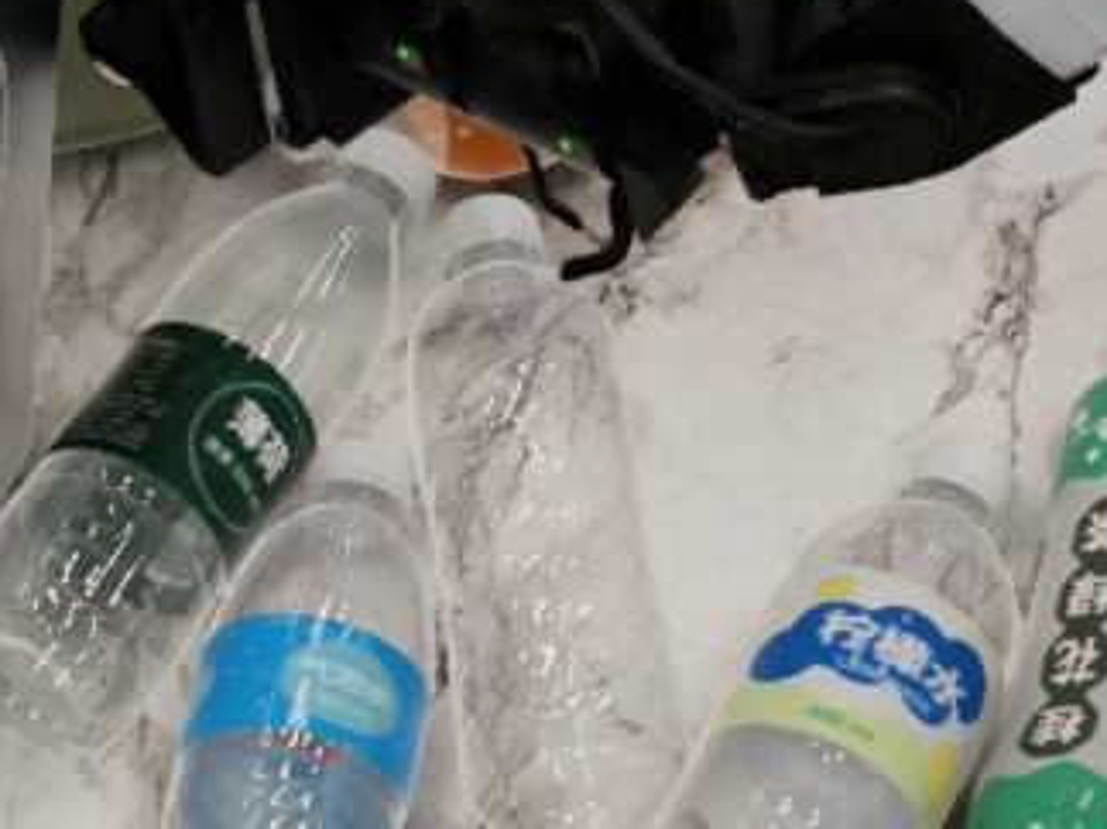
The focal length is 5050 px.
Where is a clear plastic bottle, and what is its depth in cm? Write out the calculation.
Pixel: (920, 580)
Endpoints: (754, 624), (985, 739)
Size in pixels = √((985 - 754)² + (739 - 624)²) = 258 px
Actual size ≈ 6.9 cm
Distance = focal length × actual size / size in pixels = 5050 × 6.9 / 258 = 135.1 cm
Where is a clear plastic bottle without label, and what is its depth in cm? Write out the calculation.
Pixel: (556, 594)
Endpoints: (431, 548), (644, 518)
Size in pixels = √((644 - 431)² + (548 - 518)²) = 215 px
Actual size ≈ 6.0 cm
Distance = focal length × actual size / size in pixels = 5050 × 6.0 / 215 = 140.9 cm
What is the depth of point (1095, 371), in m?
1.502
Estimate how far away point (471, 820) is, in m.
1.393
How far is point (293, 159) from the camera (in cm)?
153.1
